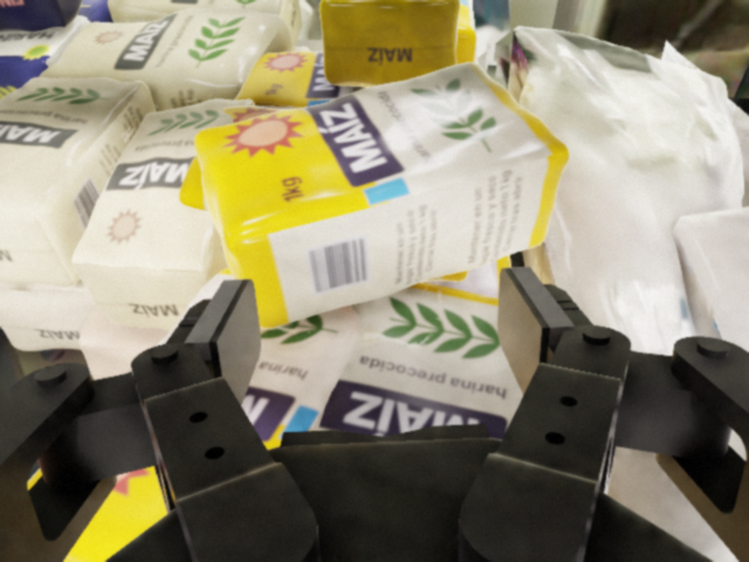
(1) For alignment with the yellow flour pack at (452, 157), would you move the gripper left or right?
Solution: right
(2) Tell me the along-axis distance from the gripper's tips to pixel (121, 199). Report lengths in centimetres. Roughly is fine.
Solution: 21
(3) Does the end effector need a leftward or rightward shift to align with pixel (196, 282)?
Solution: left
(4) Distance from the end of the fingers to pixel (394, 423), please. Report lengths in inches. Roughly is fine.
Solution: 4
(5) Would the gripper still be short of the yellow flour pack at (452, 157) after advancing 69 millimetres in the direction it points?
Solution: Yes
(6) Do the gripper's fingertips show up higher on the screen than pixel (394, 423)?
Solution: Yes
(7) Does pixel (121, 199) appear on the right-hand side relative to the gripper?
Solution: No
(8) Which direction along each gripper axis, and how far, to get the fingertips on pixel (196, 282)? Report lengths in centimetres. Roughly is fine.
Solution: 10 left; 6 down; 16 forward
